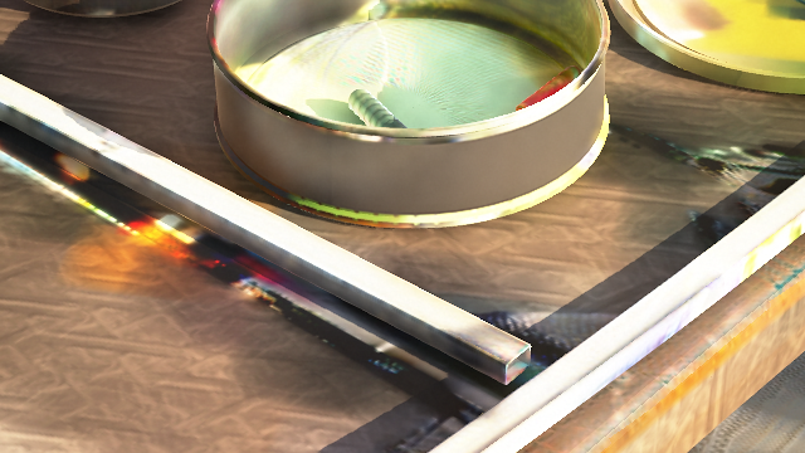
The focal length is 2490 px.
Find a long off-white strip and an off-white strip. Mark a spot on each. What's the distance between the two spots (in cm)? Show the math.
Long off-white strip: pixel (643, 330), depth ≈ 72.9 cm
Off-white strip: pixel (162, 188), depth ≈ 79.4 cm
Gap across the image ≈ 15.3 cm
Depth gap = 79.4 - 72.9 = 6.5 cm
Distance = √(gap across the image² + depth gap²) = √(15.3² + 6.5²) = 16.6 cm
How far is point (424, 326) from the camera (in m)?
0.740
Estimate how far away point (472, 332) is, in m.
0.735
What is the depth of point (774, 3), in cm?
89.2
